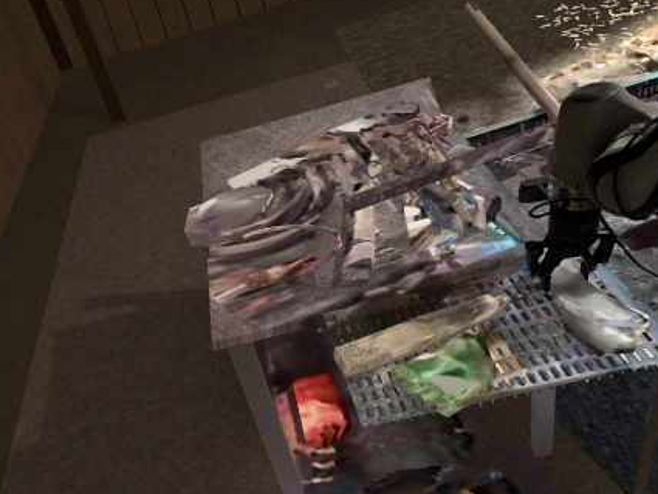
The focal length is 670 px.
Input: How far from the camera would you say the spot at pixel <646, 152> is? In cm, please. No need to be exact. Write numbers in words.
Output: ninety-one centimetres
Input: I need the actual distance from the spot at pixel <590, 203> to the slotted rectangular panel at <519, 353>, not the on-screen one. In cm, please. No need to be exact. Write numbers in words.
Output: twenty-eight centimetres
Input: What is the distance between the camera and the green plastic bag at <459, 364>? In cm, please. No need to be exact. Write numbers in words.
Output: one hundred fifteen centimetres
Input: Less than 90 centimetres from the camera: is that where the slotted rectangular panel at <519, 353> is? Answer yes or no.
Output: no
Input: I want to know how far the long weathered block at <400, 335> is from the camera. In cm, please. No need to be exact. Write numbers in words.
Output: one hundred twenty-one centimetres
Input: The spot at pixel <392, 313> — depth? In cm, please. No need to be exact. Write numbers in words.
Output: one hundred thirty-one centimetres
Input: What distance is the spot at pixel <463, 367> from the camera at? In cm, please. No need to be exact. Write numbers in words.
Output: one hundred fourteen centimetres
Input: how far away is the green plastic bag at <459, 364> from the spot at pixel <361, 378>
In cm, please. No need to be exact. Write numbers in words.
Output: seventeen centimetres
